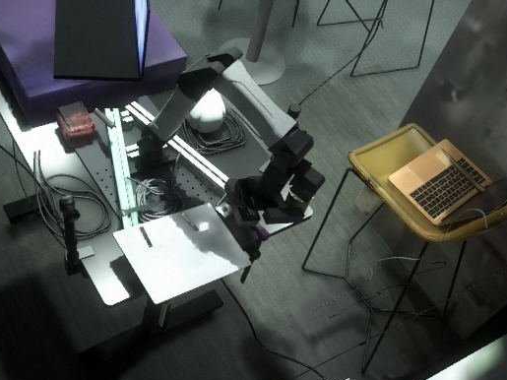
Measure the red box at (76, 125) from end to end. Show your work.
Real size ~ 10.9 cm
Edges: (70, 104), (81, 143)
Size in the image = sqrt((81 - 70)**2 + (143 - 104)**2) = 41 px
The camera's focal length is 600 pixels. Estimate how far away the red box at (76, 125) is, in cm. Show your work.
Distance from the camera = focal length * real size / size in the image = 600 * 10.9 / 41 = 159.5 cm
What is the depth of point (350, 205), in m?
2.784
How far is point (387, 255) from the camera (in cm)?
264.3
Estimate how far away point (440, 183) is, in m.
1.891
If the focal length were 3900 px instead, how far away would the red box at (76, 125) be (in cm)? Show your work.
Distance from the camera = focal length * real size / size in the image = 3900 * 10.9 / 41 = 1036.8 cm
